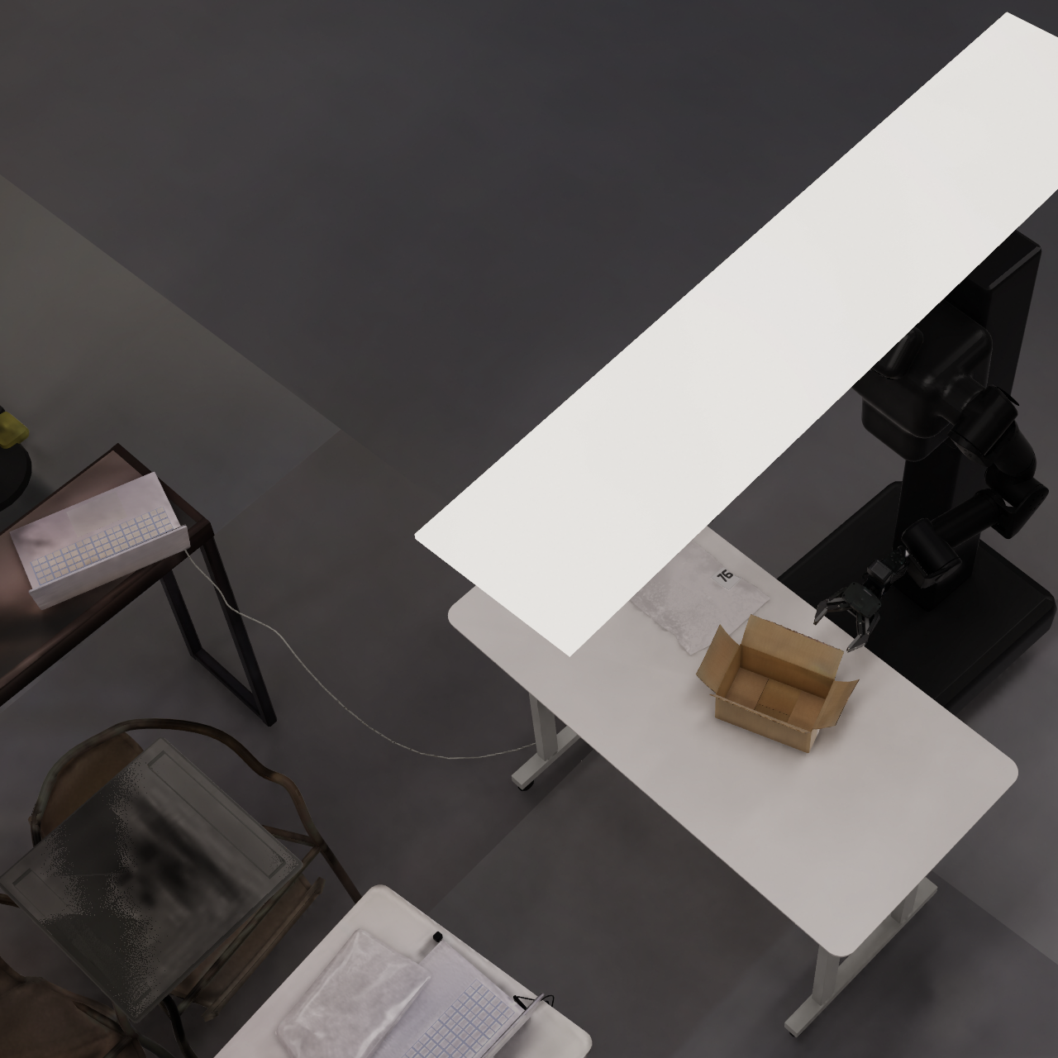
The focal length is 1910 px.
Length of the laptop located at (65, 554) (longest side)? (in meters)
0.36 m
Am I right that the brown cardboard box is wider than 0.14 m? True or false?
true
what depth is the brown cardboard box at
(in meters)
4.17 m
